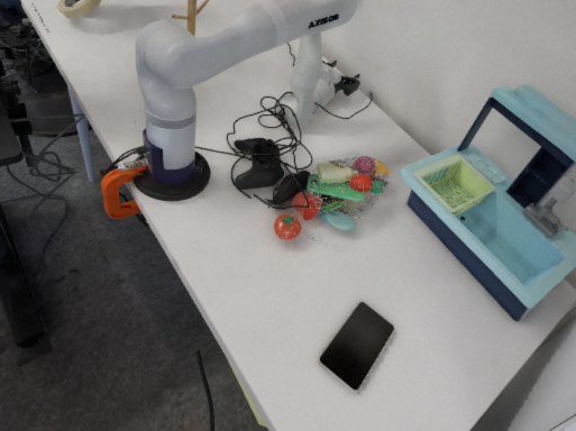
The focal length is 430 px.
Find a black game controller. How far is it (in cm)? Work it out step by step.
Pixel: (265, 167)
Edge pixels: (245, 172), (283, 172)
Size in the image = 283 - 245 = 38 px
True size ~ 8.7 cm
Distance from the camera = focal length * true size / size in the image = 430 * 8.7 / 38 = 98.4 cm
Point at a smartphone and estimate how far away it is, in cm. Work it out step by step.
Pixel: (366, 340)
Edge pixels: (337, 331), (376, 360)
Size in the image = sqrt((376 - 337)**2 + (360 - 331)**2) = 49 px
True size ~ 8.6 cm
Distance from the camera = focal length * true size / size in the image = 430 * 8.6 / 49 = 75.5 cm
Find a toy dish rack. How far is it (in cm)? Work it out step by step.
Pixel: (471, 188)
Edge pixels: (436, 162), (477, 204)
Size in the image = sqrt((477 - 436)**2 + (204 - 162)**2) = 59 px
True size ~ 15.0 cm
Distance from the camera = focal length * true size / size in the image = 430 * 15.0 / 59 = 109.3 cm
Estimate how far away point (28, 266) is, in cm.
143.0
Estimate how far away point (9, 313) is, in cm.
123.5
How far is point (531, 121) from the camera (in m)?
0.964
